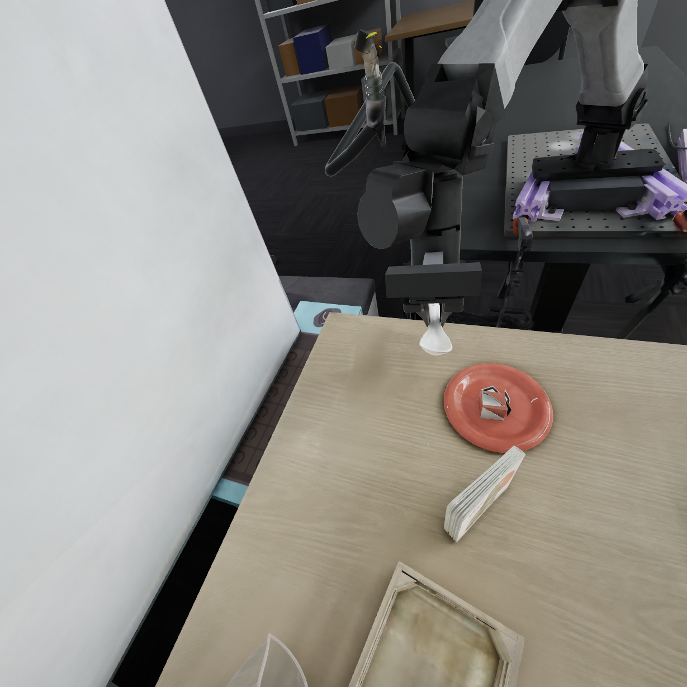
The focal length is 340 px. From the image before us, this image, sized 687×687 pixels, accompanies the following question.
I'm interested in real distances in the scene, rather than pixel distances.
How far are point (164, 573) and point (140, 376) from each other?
301 mm

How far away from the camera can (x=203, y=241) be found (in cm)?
45.9

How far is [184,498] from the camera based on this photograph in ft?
1.616

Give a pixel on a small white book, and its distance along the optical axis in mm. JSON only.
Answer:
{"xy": [477, 492], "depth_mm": 308}

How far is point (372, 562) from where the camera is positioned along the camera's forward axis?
1.225ft

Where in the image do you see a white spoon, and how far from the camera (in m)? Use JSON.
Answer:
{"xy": [440, 342], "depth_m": 0.479}

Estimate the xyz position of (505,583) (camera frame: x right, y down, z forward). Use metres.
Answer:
(0.163, 0.242, 0.341)

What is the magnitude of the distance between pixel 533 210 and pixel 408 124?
0.434m

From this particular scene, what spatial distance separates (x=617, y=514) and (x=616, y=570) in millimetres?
55

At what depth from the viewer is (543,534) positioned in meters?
0.362

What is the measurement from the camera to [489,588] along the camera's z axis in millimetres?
341

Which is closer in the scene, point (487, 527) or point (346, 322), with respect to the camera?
point (487, 527)

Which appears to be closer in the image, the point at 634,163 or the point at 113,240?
the point at 113,240

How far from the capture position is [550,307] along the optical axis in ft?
2.597

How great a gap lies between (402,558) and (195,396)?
13.48 inches

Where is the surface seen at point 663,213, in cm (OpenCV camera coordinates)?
(54.5, -22.2, 57.9)

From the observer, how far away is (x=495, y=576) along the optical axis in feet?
1.136

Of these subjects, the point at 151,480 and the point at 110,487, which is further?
the point at 151,480

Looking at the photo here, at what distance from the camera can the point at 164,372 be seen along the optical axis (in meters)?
0.428
